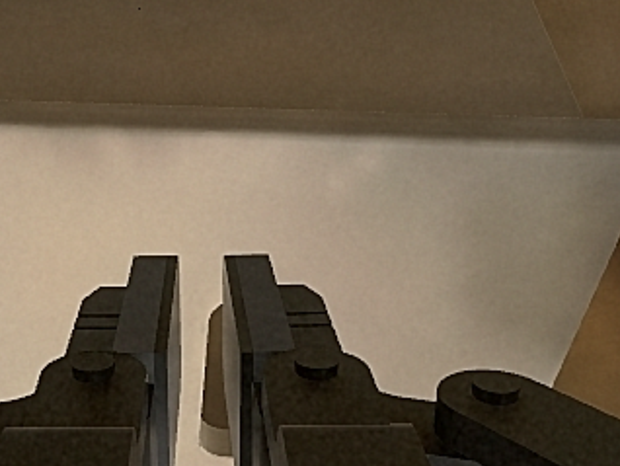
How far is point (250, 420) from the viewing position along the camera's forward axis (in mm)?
128

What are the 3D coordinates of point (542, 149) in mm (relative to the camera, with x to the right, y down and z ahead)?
(43, -16, 210)

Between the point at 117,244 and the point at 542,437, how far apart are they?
0.420 ft

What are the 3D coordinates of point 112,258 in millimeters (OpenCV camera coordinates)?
(-42, 5, 220)

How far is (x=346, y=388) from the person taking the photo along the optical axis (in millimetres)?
115

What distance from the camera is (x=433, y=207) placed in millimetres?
217

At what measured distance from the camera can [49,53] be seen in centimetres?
22.7

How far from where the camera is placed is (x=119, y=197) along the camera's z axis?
0.684 feet

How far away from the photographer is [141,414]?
0.353 ft

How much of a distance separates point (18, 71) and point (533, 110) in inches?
4.27

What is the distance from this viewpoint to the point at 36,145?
0.20 meters

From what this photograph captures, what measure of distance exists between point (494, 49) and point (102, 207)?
0.316 ft

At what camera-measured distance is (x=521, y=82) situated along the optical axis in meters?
0.24

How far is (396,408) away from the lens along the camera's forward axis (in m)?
0.12

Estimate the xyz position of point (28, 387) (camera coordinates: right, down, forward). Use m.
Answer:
(-0.067, 0.037, 0.246)
